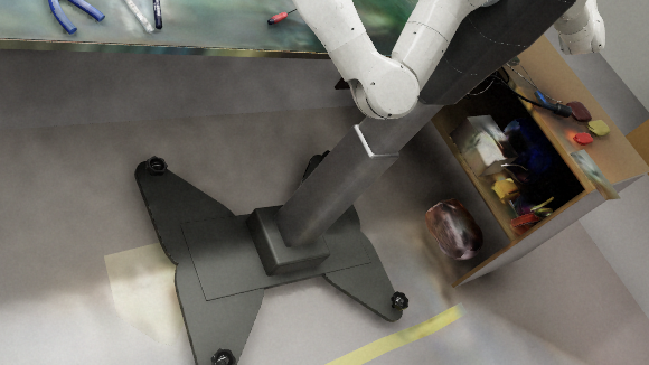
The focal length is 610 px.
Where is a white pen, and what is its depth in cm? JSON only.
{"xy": [128, 1], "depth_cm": 119.4}
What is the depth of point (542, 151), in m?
2.319
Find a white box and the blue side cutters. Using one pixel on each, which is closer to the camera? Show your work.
White box: at (483, 148), depth ≈ 227.1 cm
Blue side cutters: at (83, 3), depth ≈ 111.8 cm
Depths: 111.8 < 227.1
Closer: blue side cutters
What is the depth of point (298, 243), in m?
1.908
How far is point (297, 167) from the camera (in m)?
2.356
